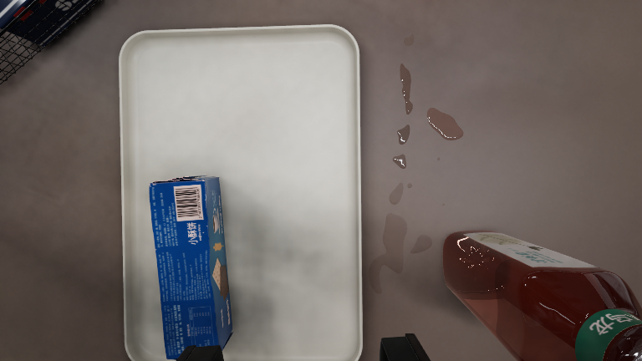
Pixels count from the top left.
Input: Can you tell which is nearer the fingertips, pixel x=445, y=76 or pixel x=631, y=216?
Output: Pixel x=445, y=76
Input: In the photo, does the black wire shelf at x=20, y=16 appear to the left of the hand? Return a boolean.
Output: True
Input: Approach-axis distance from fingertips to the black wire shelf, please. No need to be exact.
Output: 0.17 metres
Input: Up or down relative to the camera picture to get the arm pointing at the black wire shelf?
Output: Up
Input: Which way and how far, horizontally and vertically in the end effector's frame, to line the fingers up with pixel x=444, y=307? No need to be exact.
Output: 0.14 metres right; 0.06 metres down
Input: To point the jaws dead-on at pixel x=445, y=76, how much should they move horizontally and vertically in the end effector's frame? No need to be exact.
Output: 0.14 metres right; 0.19 metres up
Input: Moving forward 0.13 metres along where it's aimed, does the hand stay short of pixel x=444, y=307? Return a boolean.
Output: True
